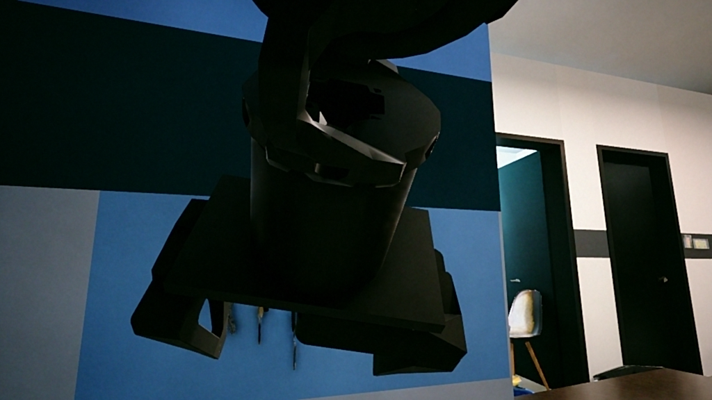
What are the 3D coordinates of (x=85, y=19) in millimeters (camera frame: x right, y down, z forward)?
(-355, -236, 497)

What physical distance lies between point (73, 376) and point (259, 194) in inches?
18.28

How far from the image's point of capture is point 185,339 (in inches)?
6.16

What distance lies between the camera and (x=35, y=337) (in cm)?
42.3

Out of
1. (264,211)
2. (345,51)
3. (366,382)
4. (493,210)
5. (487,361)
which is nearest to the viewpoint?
(345,51)

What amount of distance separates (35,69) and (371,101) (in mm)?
543

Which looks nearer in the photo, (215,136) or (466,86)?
(215,136)

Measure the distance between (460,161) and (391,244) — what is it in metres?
0.503

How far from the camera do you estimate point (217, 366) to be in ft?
1.552

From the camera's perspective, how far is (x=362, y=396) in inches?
20.47

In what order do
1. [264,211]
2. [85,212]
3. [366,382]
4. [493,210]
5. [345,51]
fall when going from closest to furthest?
[345,51] → [264,211] → [85,212] → [366,382] → [493,210]

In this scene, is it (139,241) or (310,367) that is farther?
(310,367)

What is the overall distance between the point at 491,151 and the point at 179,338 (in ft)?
1.998

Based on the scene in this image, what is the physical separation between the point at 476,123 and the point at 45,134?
0.622 meters

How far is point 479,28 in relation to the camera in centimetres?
69.9

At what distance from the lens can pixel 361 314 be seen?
0.138m

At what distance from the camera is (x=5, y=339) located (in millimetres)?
415

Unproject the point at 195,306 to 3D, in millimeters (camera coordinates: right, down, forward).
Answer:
(-69, 46, 164)

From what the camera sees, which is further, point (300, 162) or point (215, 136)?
point (215, 136)

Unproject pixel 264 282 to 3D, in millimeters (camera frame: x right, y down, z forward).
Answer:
(-34, 31, 139)

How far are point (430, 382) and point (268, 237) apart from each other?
0.513 m

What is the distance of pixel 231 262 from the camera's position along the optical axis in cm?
14.4

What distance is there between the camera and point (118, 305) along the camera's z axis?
0.453 meters
